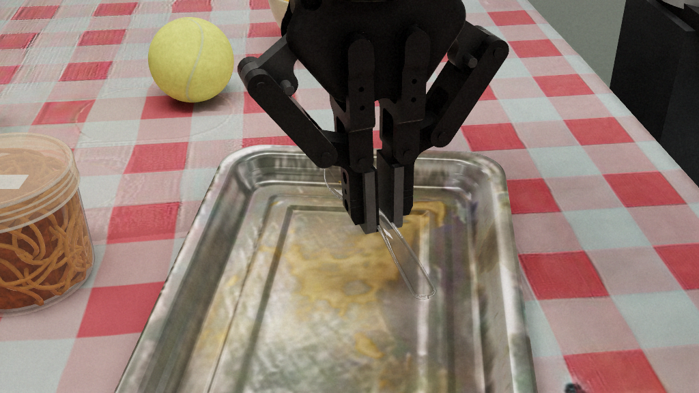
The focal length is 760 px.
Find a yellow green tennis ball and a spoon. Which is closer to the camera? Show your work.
Yellow green tennis ball: at (199, 58), depth ≈ 57.5 cm
Spoon: at (412, 280), depth ≈ 35.2 cm
Compare the depths: 35.2 < 57.5
Closer: spoon
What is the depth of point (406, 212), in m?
0.393
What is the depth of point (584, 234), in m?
0.458
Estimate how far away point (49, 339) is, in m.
0.389
